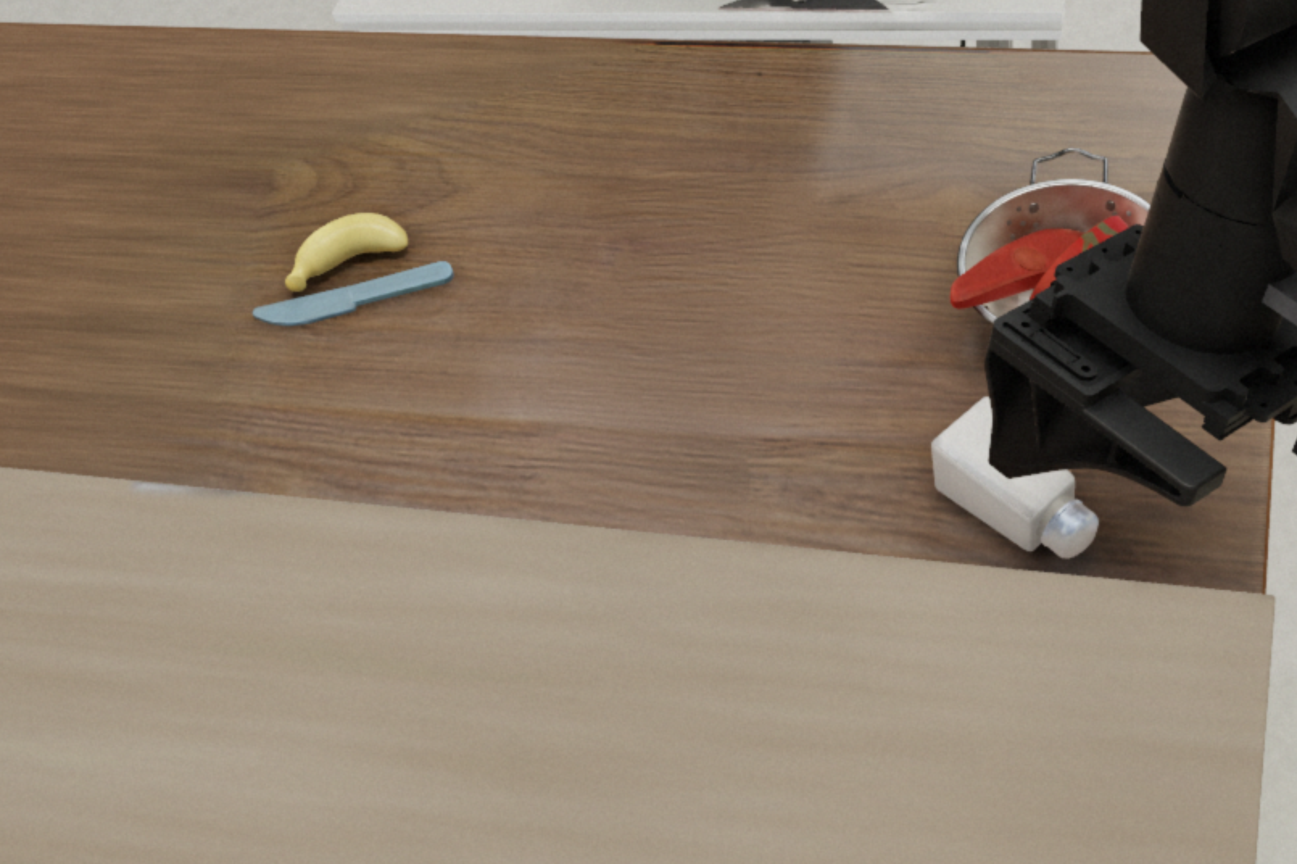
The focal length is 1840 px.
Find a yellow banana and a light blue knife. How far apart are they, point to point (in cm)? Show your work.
Yellow banana: pixel (324, 250), depth ≈ 94.0 cm
Light blue knife: pixel (442, 271), depth ≈ 93.8 cm
Offset across the image ≈ 6.1 cm
Depth offset = 94.0 - 93.8 = 0.2 cm
Straight-line distance = sqrt(offset across the image^2 + depth offset^2) = sqrt(6.1^2 + 0.2^2) = 6.1 cm
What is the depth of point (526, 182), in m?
0.971
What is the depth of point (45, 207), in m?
1.011
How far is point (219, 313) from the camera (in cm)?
94.9
